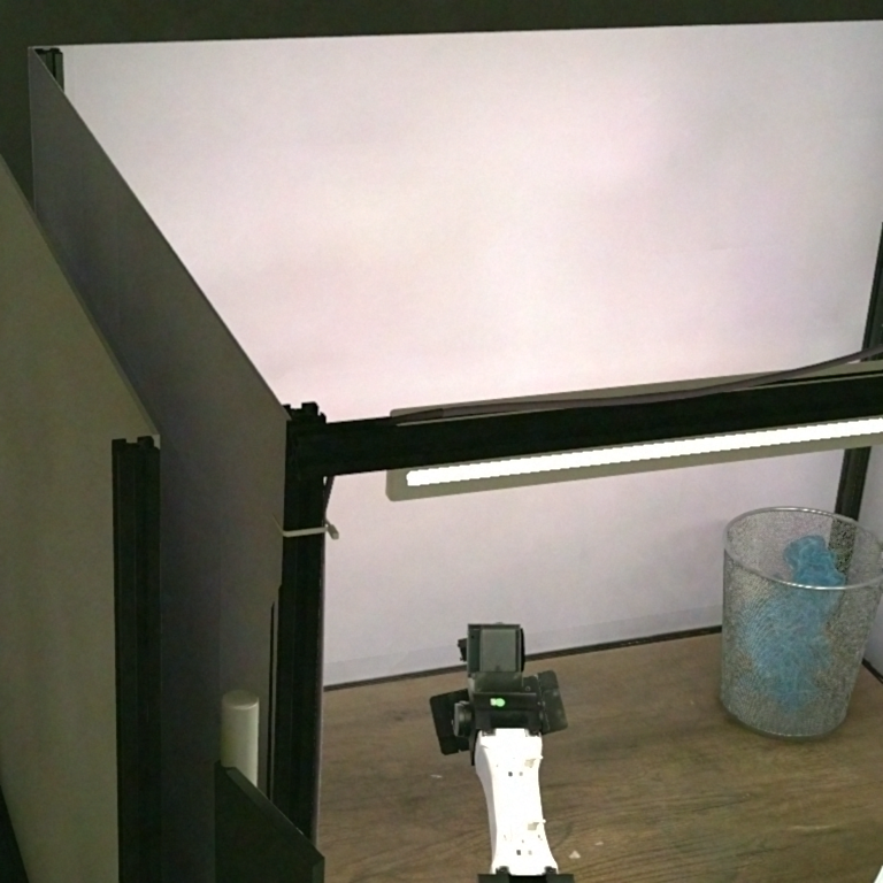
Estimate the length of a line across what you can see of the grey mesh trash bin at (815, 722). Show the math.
Real size ≈ 33.6 cm
Opposite edges: (800, 741), (803, 507)
Size in the image = √((803 - 800)² + (741 - 507)²) = 234 px
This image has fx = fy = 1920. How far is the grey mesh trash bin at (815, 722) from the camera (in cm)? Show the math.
Distance = focal length × real size / size in the image = 1920 × 33.6 / 234 = 275.7 cm
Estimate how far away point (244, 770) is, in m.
1.48
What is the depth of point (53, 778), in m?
2.08
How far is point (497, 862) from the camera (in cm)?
178.9
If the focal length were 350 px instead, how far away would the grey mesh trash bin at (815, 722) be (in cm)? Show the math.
Distance = focal length × real size / size in the image = 350 × 33.6 / 234 = 50.3 cm
